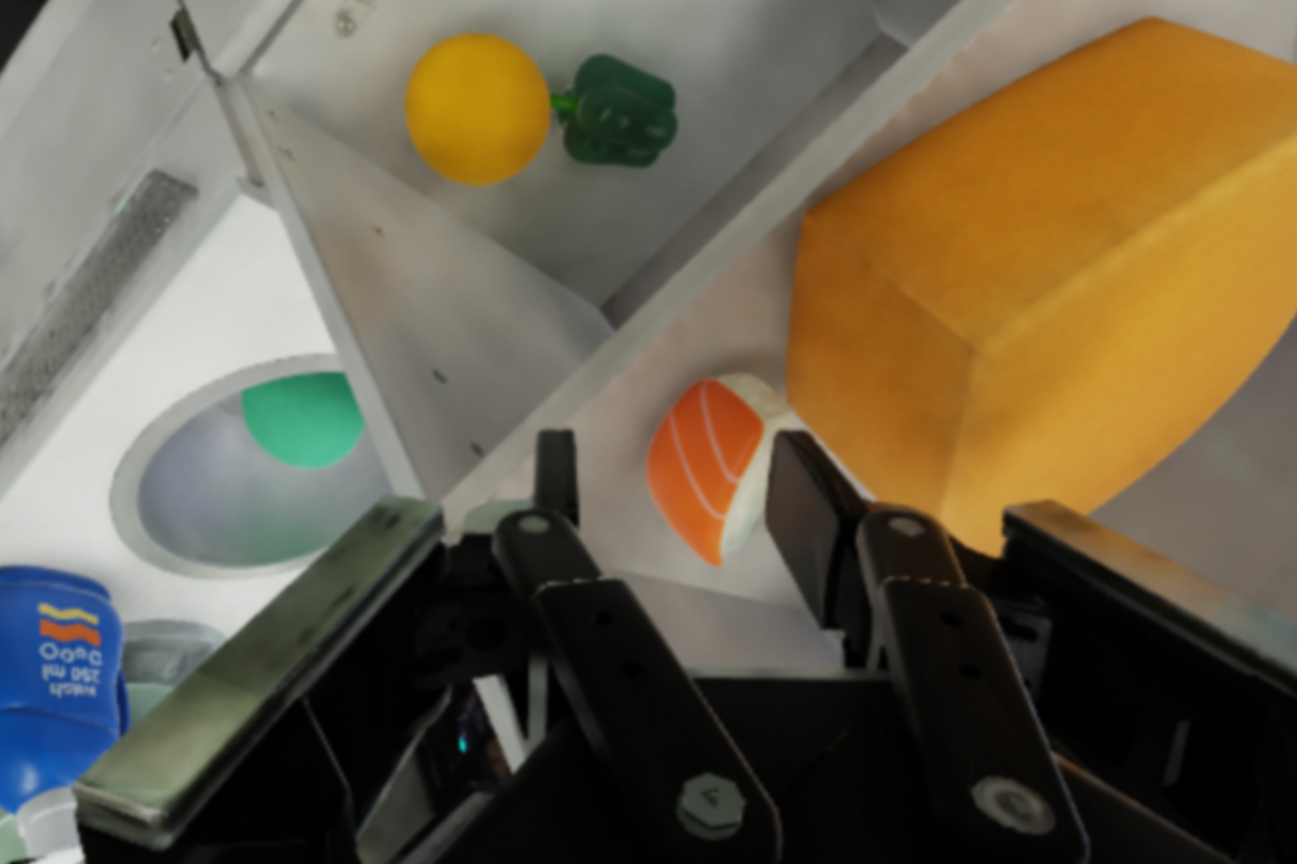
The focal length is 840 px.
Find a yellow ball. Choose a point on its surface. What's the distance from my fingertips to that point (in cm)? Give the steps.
Where the fingertips would meet: at (666, 468), depth ≈ 17.2 cm
Yellow ball: at (485, 115), depth ≈ 35.0 cm
Forward = object depth - fingertip depth = 35.0 - 17.2 = 17.8 cm
Right of the fingertips ≈ -4.7 cm
Down from the fingertips ≈ -12.9 cm
Distance = √(forward² + right² + down²) = √(17.8² + (-4.7)² + (-12.9)²) = 22.5 cm
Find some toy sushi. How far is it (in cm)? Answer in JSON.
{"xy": [729, 434], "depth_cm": 20.1}
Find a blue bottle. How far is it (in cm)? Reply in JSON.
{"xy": [22, 721], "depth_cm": 33.4}
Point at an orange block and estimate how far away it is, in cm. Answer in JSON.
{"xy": [982, 384], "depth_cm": 16.0}
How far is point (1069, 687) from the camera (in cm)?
11.6
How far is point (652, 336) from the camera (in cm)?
19.6
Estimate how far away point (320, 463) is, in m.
0.43
